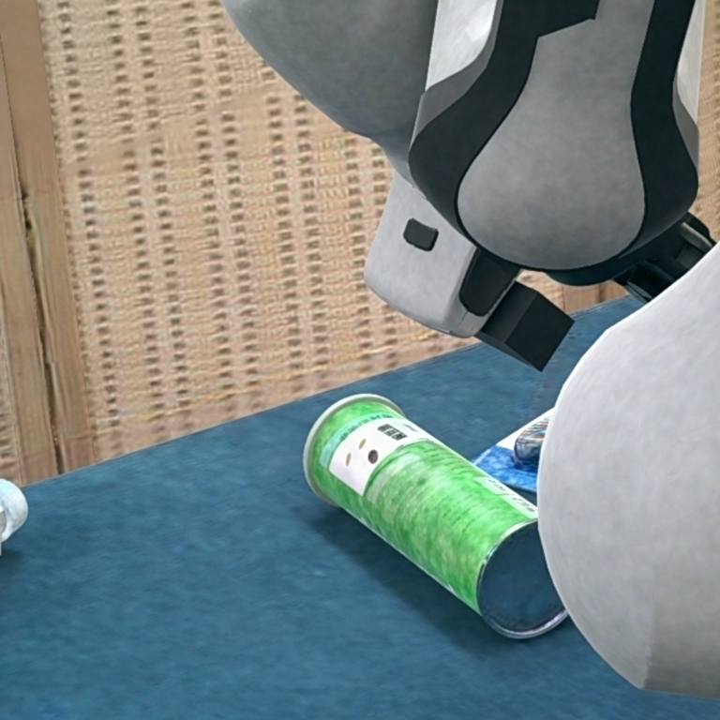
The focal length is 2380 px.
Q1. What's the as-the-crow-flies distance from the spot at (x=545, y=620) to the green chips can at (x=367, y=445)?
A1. around 0.16 meters

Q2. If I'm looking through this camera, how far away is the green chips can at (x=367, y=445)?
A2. around 1.35 meters

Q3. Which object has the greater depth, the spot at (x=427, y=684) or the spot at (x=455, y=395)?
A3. the spot at (x=455, y=395)

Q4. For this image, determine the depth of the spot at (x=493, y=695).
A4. around 1.21 meters

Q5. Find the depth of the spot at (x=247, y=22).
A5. around 0.89 meters

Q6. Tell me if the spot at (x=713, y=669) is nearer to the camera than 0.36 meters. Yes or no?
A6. no

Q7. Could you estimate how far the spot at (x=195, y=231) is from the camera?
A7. around 2.03 meters

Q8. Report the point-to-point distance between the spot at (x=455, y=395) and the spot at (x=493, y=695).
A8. around 0.39 meters

